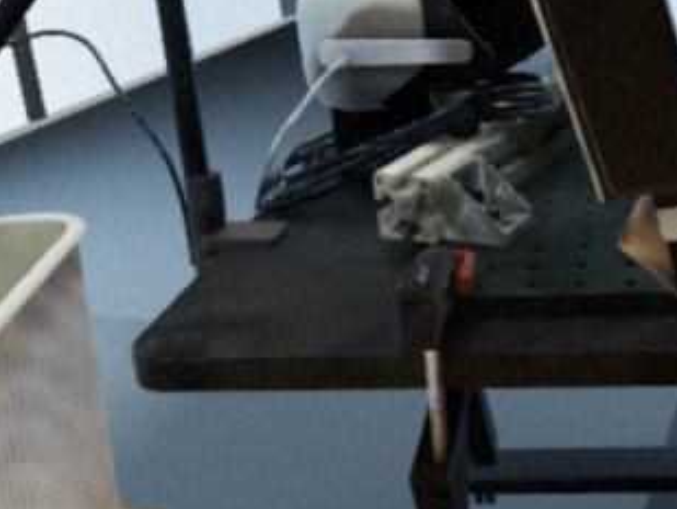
(1) The surface at (x=564, y=273): less than 100 cm from camera?
Solution: yes
(2) camera distance: the surface at (x=272, y=249) less than the surface at (x=579, y=259)?
Solution: no
(3) How much further from the camera does the surface at (x=491, y=93) appear to be than the surface at (x=577, y=360)? Tell me briefly.
Solution: Around 15.5 cm deeper.
(4) Work out how far the surface at (x=272, y=249) is from the surface at (x=579, y=259). Answer in a sentence.
Solution: I'd say 20.1 cm.
